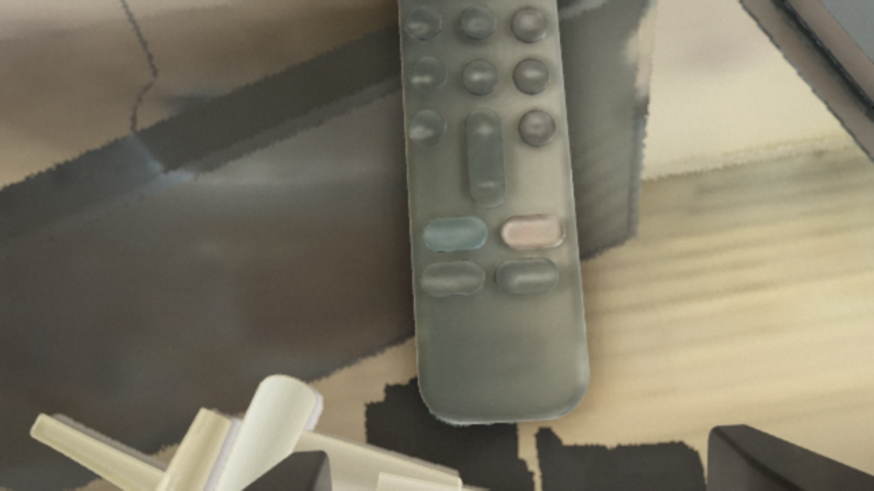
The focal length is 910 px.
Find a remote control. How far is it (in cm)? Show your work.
Location: (508, 130)
Edge pixels: (409, 213), (574, 205)
Size in pixels = sqrt((574 - 409)^2 + (213 - 205)^2) = 165 px
True size ≈ 3.4 cm
Distance from the camera = focal length * true size / size in pixels = 910 * 3.4 / 165 = 18.8 cm
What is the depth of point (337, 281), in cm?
20.6
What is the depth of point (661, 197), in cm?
20.9
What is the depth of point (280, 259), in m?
0.207
